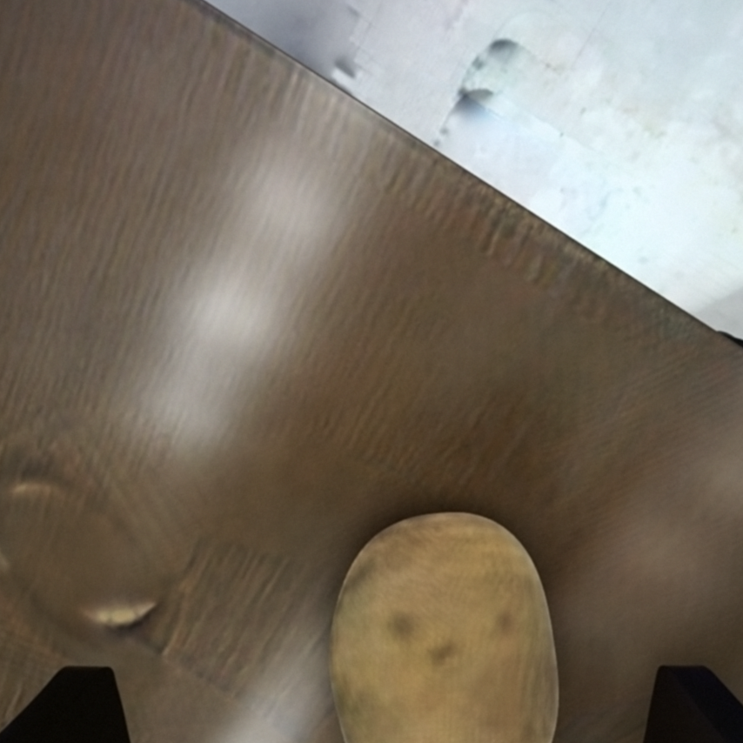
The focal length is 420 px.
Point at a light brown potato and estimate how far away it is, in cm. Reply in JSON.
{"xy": [445, 739], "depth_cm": 6.3}
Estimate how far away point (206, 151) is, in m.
0.071
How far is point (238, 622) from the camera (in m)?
0.096
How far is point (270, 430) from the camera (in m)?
0.084
